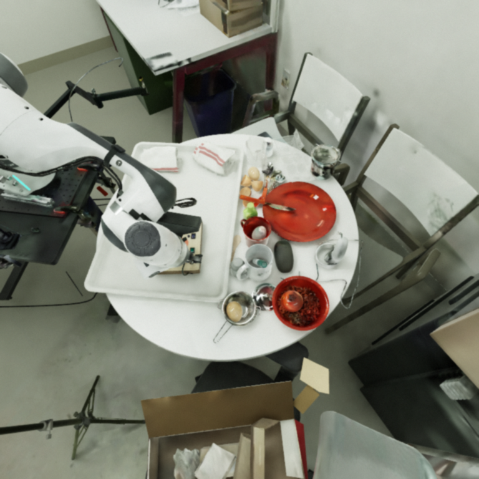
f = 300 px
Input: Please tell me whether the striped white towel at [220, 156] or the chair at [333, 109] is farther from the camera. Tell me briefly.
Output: The chair, I'd say.
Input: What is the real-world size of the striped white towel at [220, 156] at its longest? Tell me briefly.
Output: Around 15.8 centimeters long.
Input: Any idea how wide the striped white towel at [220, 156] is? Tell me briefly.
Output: Somewhere near 9.5 centimeters.
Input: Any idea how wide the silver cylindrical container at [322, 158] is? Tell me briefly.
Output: Around 10.2 centimeters across.
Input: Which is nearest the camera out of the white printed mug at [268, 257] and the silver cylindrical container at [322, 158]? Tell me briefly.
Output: The white printed mug is nearer.
